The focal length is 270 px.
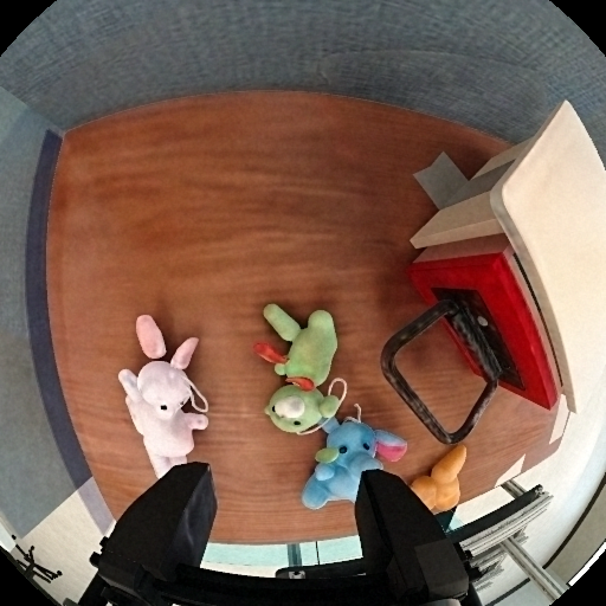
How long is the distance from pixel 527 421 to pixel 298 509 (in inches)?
10.22

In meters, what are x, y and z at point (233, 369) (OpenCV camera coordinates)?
(-0.045, 0.044, 0.169)

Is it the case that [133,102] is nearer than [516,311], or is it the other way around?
[516,311]

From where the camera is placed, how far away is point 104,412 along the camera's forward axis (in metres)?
0.16

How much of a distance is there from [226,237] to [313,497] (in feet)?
0.60

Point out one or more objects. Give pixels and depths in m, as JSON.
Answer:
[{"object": "cream box", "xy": [533, 194], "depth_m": 0.077}, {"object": "orange stuffed toy", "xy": [443, 472], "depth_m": 0.176}, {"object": "red drawer", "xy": [491, 334], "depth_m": 0.123}, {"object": "blue stuffed elephant toy", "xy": [354, 457], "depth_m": 0.143}, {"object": "pink stuffed toy", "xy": [148, 408], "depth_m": 0.139}, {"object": "green stuffed toy", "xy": [310, 404], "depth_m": 0.144}]

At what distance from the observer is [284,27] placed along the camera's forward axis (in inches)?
4.03

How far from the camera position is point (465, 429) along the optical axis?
0.14 m

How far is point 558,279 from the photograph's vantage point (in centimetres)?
8.1

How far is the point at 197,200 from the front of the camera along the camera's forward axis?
0.518 ft

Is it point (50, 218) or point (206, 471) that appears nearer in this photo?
point (206, 471)

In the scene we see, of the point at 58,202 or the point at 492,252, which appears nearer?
the point at 492,252

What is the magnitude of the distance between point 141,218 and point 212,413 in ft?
0.47

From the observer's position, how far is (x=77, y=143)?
14.1cm

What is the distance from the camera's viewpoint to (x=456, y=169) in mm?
174

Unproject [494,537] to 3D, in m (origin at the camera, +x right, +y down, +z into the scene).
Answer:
(0.272, 0.334, 0.205)

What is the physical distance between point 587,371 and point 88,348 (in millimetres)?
337

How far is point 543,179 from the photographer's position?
0.254ft
